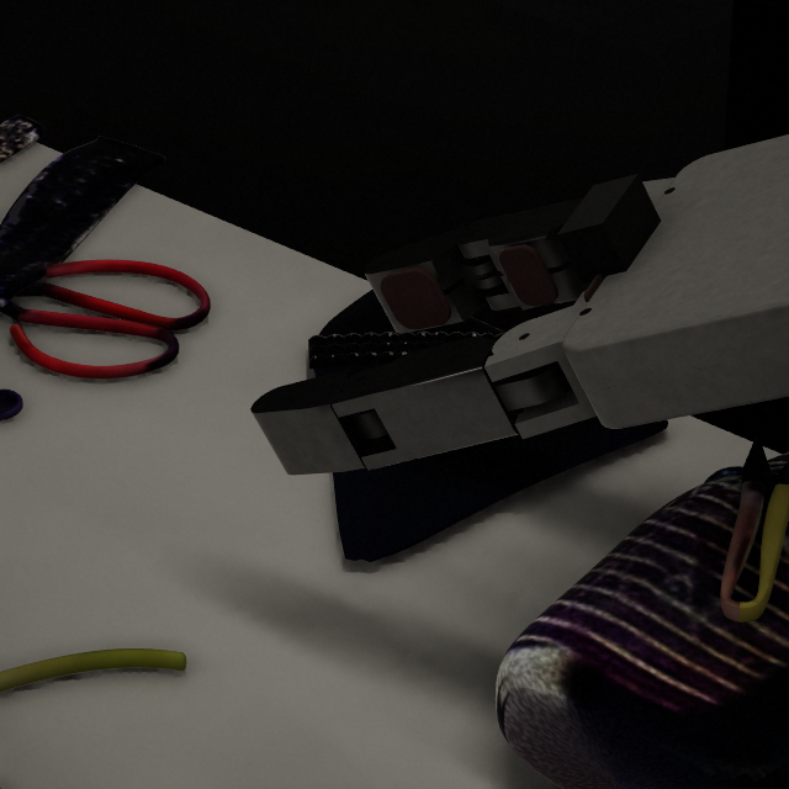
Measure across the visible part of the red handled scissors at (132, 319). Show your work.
Actual size ≈ 9.9 cm
Endpoints: (12, 319), (204, 319)
Size in the image = 204 − 12 = 192 px
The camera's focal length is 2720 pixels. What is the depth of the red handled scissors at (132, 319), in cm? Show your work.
Distance = focal length × actual size / size in the image = 2720 × 9.9 / 192 = 140.2 cm
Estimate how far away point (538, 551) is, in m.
1.243
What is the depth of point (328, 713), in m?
1.161
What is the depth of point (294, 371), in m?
1.357
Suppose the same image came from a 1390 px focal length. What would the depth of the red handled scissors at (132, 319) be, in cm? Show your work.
Distance = focal length × actual size / size in the image = 1390 × 9.9 / 192 = 71.7 cm
